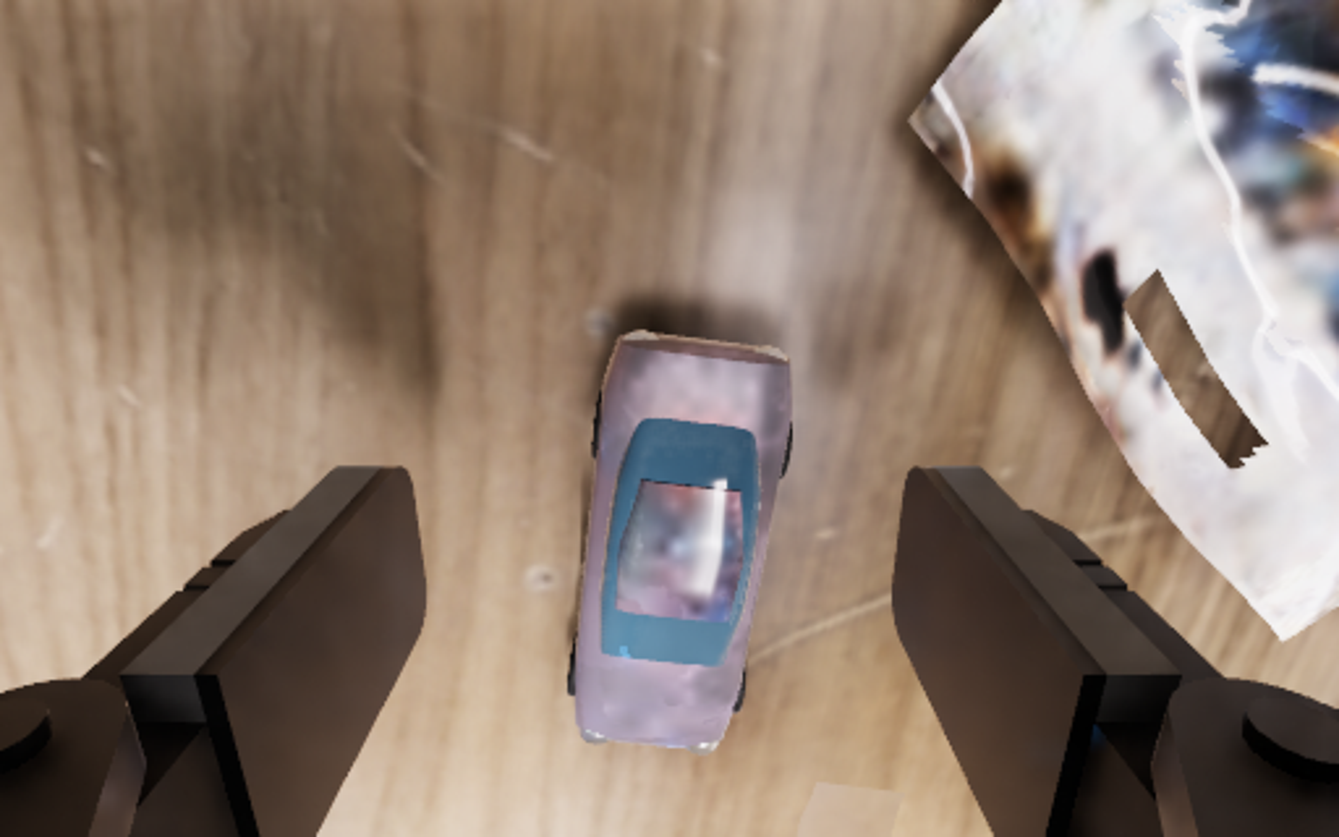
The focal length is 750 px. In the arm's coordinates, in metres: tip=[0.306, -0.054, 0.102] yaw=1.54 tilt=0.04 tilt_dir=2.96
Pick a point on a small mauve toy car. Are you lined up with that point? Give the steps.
Small mauve toy car: at (676, 558)
Where the gripper would land: (659, 488)
Error right in the image ~ 0.002 m
Error up in the image ~ -0.010 m
Image right, in the arm's axes = (cos(yaw), sin(yaw)) = (cos(1.54), sin(1.54)) = (0.031, 1.000)
Image up, in the arm's axes = (-sin(yaw), cos(yaw)) = (-1.000, 0.031)
Move = error right * image right + error up * image up = 0.002 * (0.031, 1.000) + (-0.010) * (-1.000, 0.031) = (0.010, 0.002) m
New position = tip + move = (0.306, -0.054) + (0.010, 0.002) = (0.316, -0.052) m
Length of the move = sqrt(0.010**2 + 0.002**2) = 0.010 m
Lined up (within 0.02 m)? 0.010 < 0.02, so yes
